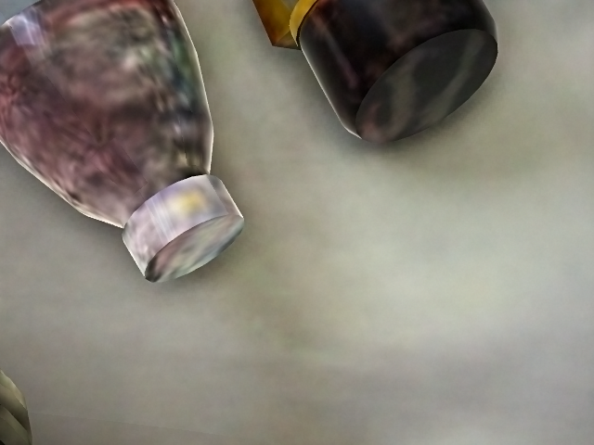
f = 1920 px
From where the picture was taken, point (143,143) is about 48.4 cm away.
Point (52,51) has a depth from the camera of 48.5 cm.
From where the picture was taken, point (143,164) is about 48.5 cm away.
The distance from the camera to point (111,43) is 48.6 cm.
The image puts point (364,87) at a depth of 50.9 cm.
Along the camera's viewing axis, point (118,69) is 48.5 cm out.
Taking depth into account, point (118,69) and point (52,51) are 1.7 cm apart.
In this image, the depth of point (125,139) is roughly 48.3 cm.
